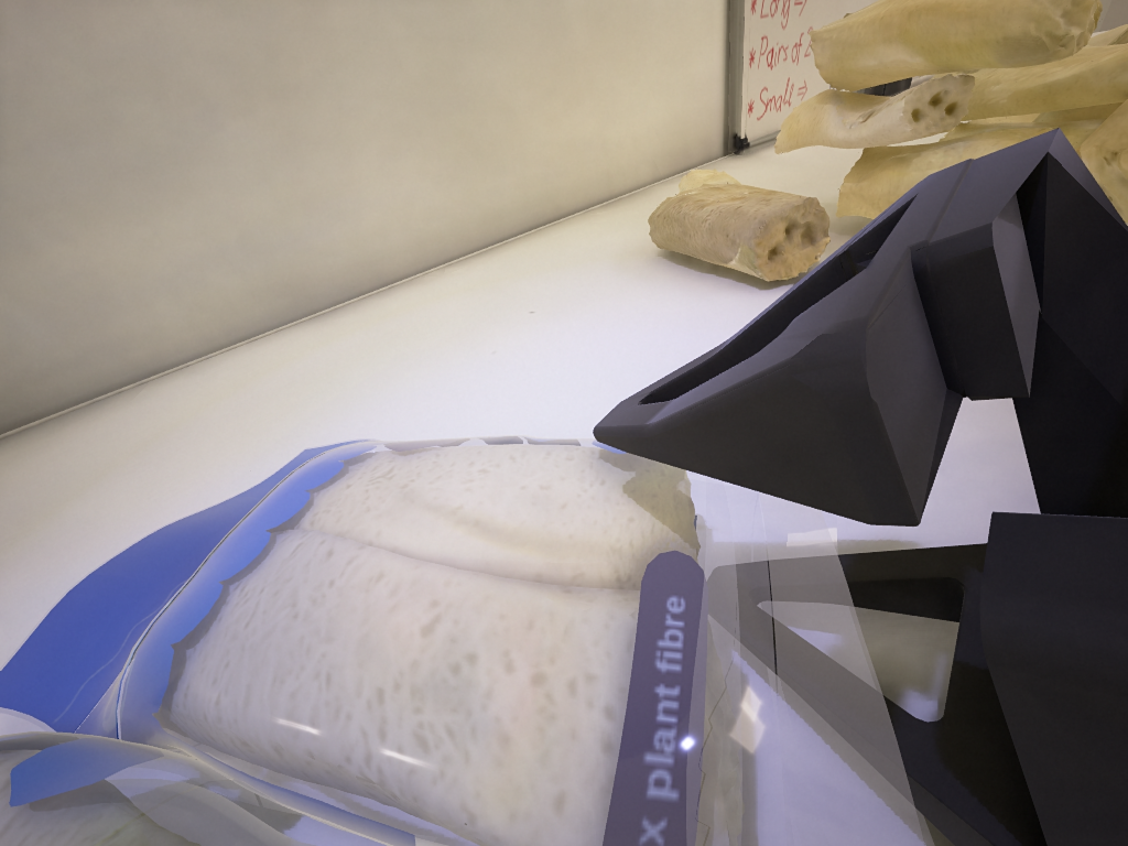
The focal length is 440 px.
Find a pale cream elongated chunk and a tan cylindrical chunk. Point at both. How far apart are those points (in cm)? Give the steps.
Pale cream elongated chunk: at (920, 111), depth ≈ 30.1 cm
Tan cylindrical chunk: at (758, 219), depth ≈ 31.6 cm
Offset in the image plane ≈ 12.2 cm
Depth offset = 31.6 - 30.1 = 1.5 cm
Total distance = √(offset in the image plane² + depth offset²) = √(12.2² + 1.5²) = 12.3 cm
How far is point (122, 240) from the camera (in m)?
0.378
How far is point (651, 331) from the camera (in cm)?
31.2
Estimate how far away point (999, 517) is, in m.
0.057
